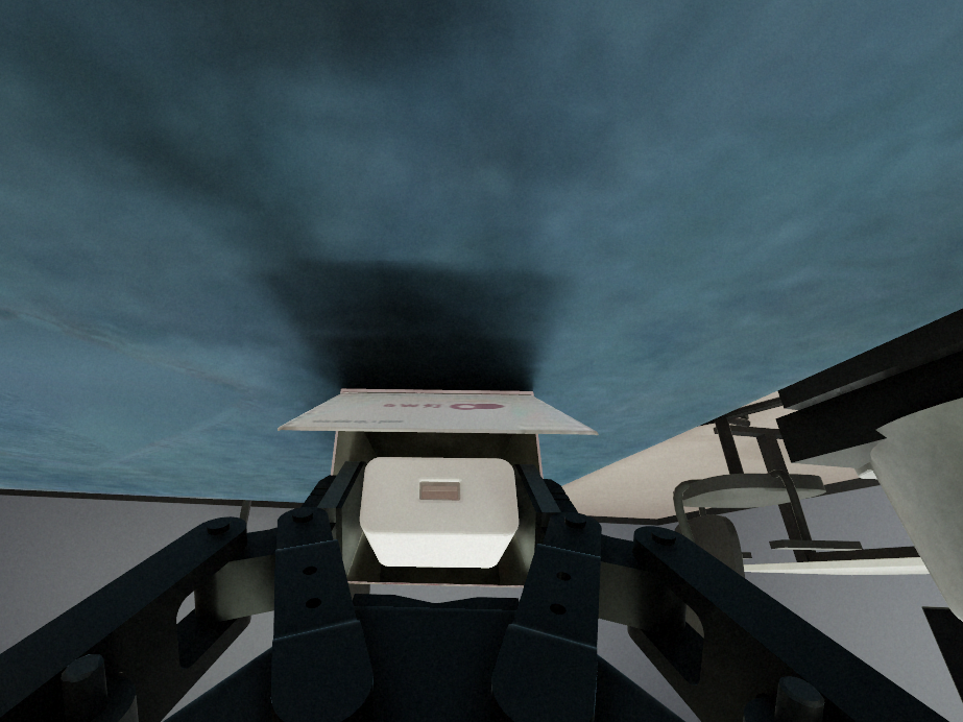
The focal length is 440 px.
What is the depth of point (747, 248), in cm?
13.1
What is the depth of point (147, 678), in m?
0.078
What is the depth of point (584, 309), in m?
0.161
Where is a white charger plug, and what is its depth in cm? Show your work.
Position in the image: (464, 509)
Edges: (360, 511), (518, 513)
Size in the image = √((518 - 360)² + (513 - 511)²) = 158 px
Actual size ≈ 5.0 cm
Distance from the camera = focal length · actual size / size in the image = 440 · 5.0 / 158 = 13.9 cm
